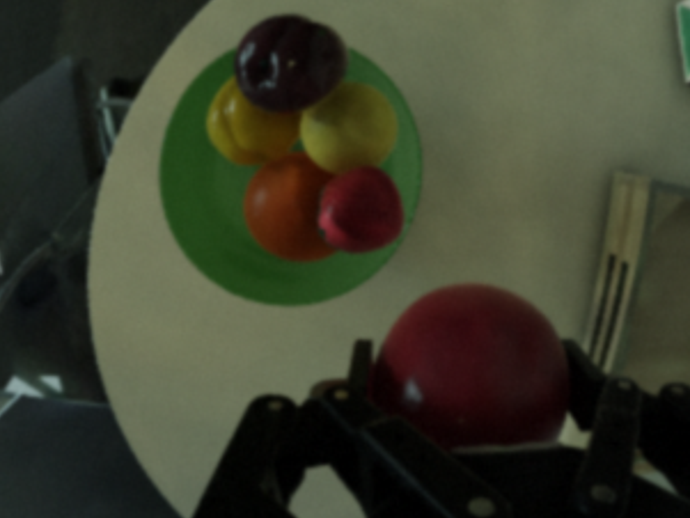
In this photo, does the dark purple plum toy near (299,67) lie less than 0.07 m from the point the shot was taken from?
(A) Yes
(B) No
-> (B) No
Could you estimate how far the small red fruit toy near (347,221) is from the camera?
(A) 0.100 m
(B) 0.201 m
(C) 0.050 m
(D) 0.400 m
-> (B) 0.201 m
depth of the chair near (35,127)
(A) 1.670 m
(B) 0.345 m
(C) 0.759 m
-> (C) 0.759 m
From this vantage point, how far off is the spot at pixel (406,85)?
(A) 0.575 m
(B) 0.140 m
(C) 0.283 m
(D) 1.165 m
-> (C) 0.283 m
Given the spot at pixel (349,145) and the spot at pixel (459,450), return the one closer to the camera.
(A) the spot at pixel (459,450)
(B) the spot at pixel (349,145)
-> (A) the spot at pixel (459,450)
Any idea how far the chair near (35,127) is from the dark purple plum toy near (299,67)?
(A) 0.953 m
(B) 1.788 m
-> (A) 0.953 m
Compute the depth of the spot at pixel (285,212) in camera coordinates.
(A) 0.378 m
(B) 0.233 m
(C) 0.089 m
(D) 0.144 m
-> (B) 0.233 m
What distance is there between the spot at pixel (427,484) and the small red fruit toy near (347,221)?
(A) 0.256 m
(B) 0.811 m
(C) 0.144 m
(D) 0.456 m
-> (C) 0.144 m
